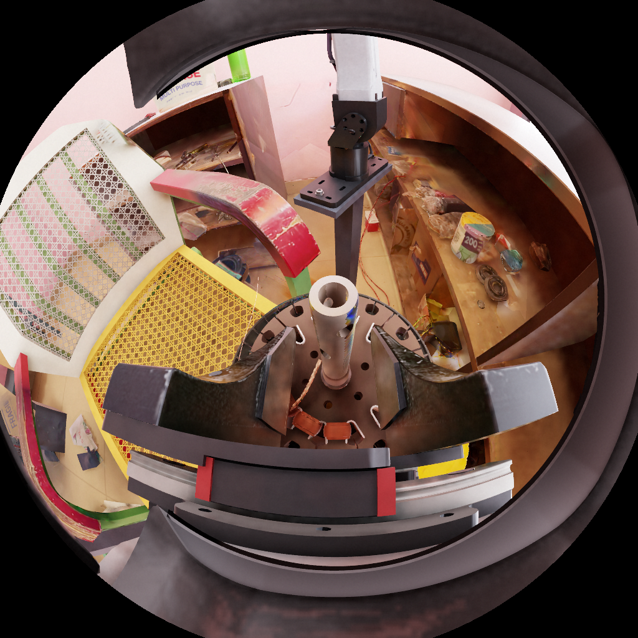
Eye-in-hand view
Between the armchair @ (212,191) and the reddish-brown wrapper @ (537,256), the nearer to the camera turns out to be the armchair.
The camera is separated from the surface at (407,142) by 83.2 cm.
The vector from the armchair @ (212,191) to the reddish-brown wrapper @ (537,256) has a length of 79.4 cm.
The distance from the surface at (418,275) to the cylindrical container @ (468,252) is 38.2 cm.
